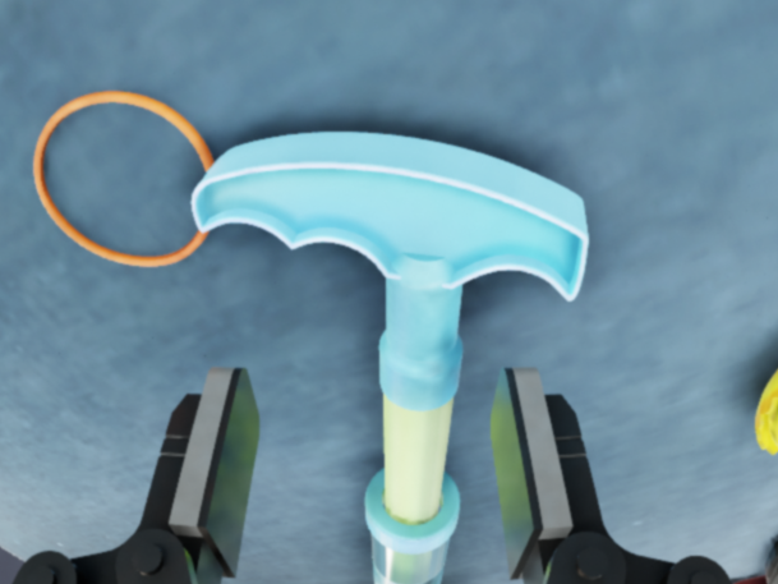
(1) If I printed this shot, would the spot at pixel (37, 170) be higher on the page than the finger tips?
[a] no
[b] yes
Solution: b
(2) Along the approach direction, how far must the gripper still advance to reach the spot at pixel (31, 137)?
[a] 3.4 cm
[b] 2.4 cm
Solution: a
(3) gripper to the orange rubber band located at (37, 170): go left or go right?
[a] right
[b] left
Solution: b
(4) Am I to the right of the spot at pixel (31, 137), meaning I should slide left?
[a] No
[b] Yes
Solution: b
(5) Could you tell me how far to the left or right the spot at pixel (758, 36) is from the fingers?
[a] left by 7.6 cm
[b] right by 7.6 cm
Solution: b
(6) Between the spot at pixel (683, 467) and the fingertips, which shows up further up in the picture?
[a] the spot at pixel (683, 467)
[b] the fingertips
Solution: b
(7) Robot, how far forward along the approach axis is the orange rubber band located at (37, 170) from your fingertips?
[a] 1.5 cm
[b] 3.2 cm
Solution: b
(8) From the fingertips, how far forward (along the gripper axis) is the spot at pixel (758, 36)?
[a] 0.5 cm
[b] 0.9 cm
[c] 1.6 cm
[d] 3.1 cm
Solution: d
